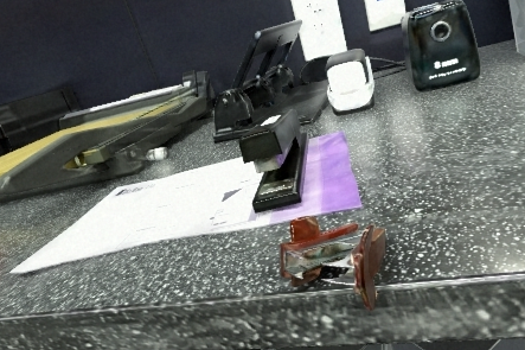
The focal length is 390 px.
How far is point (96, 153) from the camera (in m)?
0.47
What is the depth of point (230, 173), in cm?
39.9
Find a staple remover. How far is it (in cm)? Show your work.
Pixel: (349, 243)
Endpoints: (279, 248), (379, 268)
Size in the image = sqrt((379 - 279)^2 + (268 - 248)^2) = 102 px
True size ≈ 4.9 cm
Distance = focal length * true size / size in the image = 390 * 4.9 / 102 = 18.7 cm
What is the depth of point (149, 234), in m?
0.31
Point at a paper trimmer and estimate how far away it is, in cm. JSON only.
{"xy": [94, 156], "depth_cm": 46.9}
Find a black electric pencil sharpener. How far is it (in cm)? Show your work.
Pixel: (440, 59)
Endpoints: (428, 4), (449, 86)
Size in the image = sqrt((449 - 428)^2 + (86 - 4)^2) = 85 px
True size ≈ 10.3 cm
Distance = focal length * true size / size in the image = 390 * 10.3 / 85 = 47.3 cm
